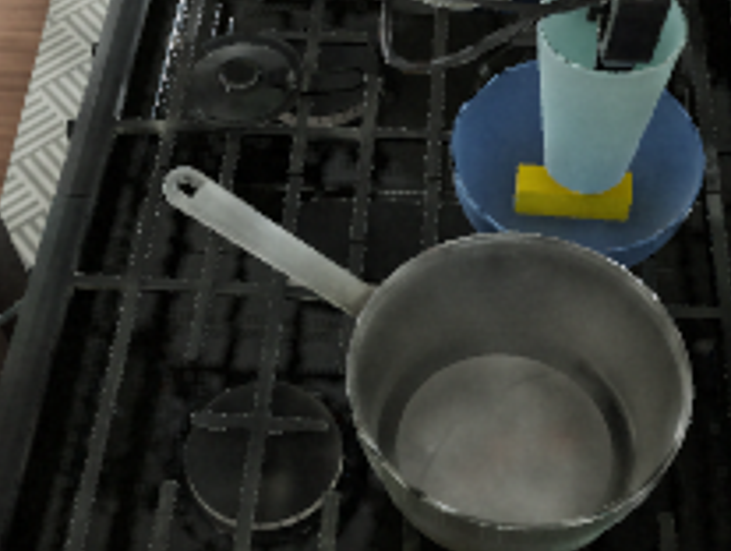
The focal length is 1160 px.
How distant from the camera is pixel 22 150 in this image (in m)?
2.13

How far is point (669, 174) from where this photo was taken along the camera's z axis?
81.8 centimetres

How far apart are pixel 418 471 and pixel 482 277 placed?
127mm

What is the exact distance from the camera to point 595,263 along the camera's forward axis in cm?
69.3

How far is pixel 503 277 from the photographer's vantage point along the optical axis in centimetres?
73.1

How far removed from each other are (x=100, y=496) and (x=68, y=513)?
23 millimetres

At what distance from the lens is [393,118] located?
97.6 cm

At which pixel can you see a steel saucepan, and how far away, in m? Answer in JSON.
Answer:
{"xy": [489, 333], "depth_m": 0.765}

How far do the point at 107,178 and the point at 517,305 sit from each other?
35.6 centimetres

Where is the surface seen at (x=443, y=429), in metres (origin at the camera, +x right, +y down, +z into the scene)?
(0.049, 0.097, 0.733)

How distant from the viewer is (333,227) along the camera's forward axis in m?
0.87

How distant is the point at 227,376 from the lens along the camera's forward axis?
0.84m

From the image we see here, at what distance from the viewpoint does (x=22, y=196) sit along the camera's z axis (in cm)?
207.1

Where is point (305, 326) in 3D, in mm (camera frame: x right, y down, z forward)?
(-45, 38, 854)
